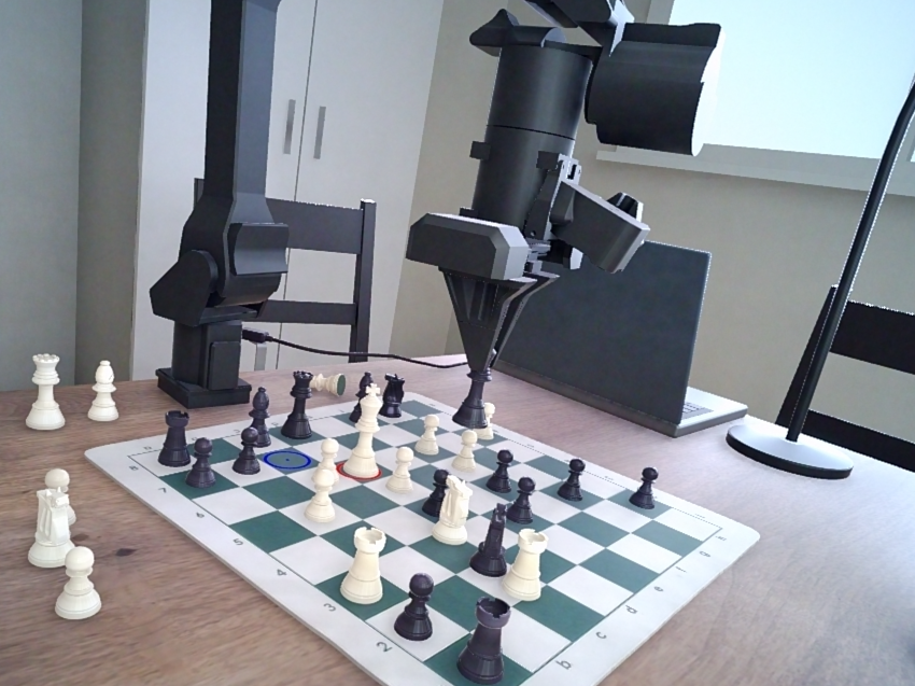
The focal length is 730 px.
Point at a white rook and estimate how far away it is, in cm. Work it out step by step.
Location: (367, 574)
Opposite edges: (360, 602), (365, 527)
Size in the image = √((365 - 360)² + (602 - 527)²) = 75 px
Real size ≈ 3.9 cm
Distance = focal length × real size / size in the image = 730 × 3.9 / 75 = 38.0 cm
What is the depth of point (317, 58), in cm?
197.7
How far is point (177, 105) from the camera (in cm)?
177.8
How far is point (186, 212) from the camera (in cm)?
188.4
